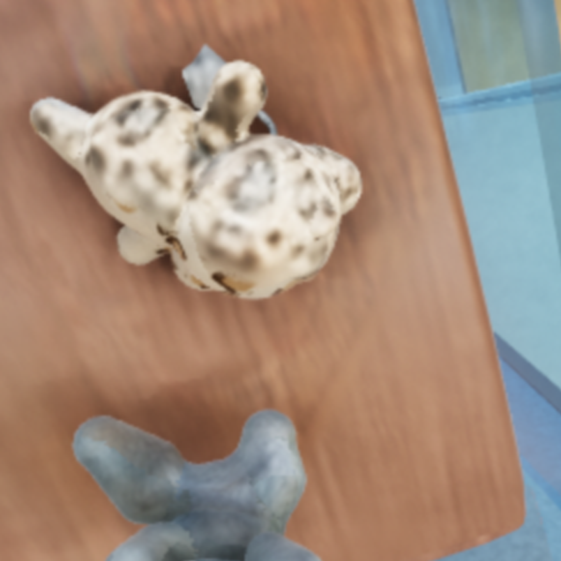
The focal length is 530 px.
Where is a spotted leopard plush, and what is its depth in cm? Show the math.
Location: (199, 176)
Opposite edges: (122, 97), (308, 279)
Size in the image = √((308 - 122)² + (279 - 97)²) = 260 px
True size ≈ 5.1 cm
Distance from the camera = focal length · true size / size in the image = 530 · 5.1 / 260 = 10.4 cm
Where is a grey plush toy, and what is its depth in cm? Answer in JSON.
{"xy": [218, 522], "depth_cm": 10.8}
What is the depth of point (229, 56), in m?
0.121
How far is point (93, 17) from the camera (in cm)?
11.7
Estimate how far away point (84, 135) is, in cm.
10.5
